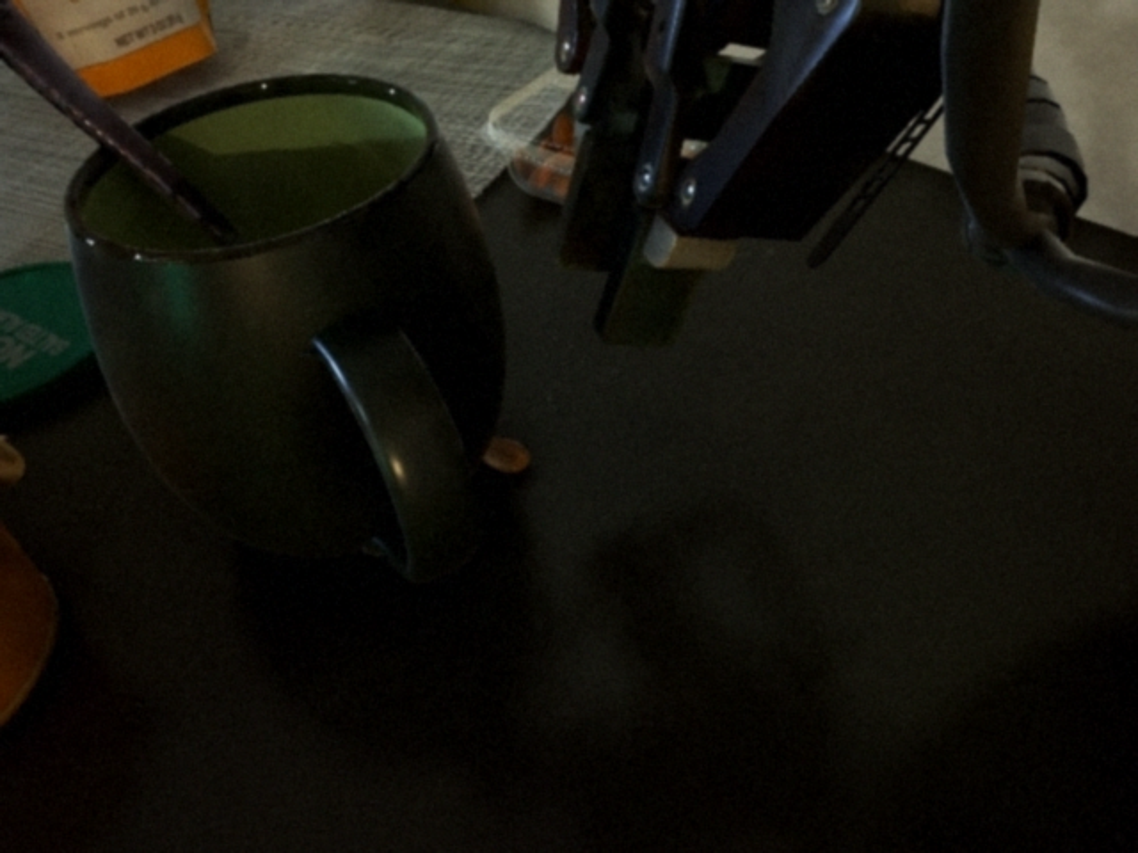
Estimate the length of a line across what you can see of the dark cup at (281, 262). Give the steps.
True size ≈ 12.8 cm
Edges: (237, 83), (354, 552)
Apparent size = √((354 − 237)² + (552 − 83)²) = 483 px
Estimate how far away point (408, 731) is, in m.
0.23
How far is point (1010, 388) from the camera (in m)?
0.30
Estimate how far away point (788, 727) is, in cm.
22.3
